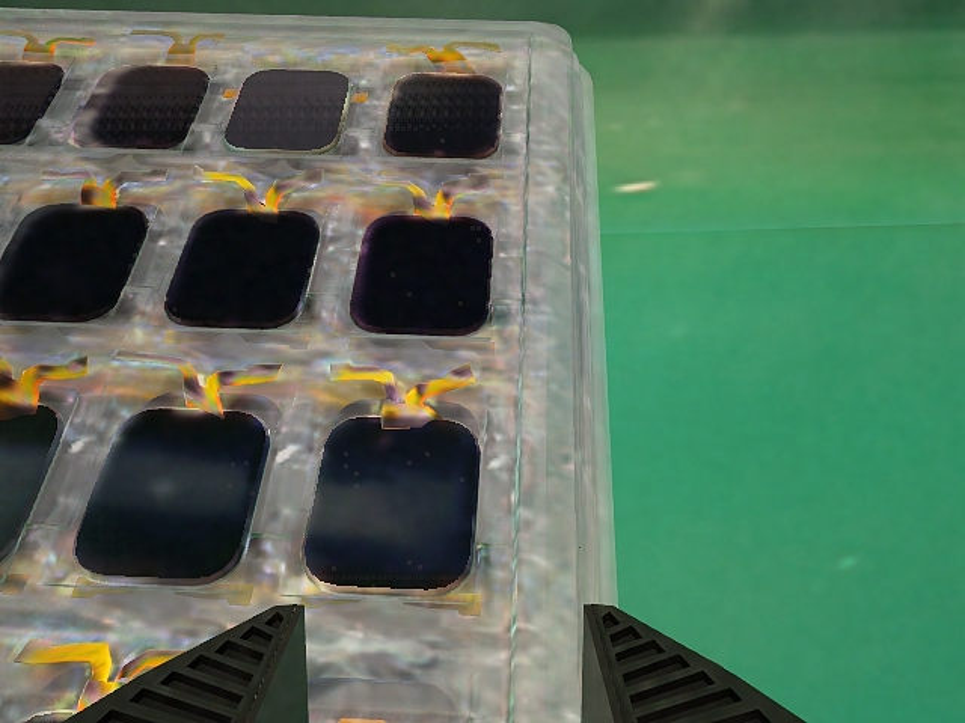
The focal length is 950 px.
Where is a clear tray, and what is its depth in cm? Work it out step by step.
Location: (551, 354)
Opposite edges: (10, 365), (605, 365)
Size in pixels = 605 - 10 = 595 px
True size: about 14.6 cm
Distance = focal length * true size / size in pixels = 950 * 14.6 / 595 = 23.3 cm
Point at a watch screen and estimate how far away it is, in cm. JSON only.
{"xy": [196, 529], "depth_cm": 20.4}
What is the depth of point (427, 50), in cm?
32.3
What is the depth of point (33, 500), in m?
0.209
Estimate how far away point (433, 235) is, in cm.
26.5
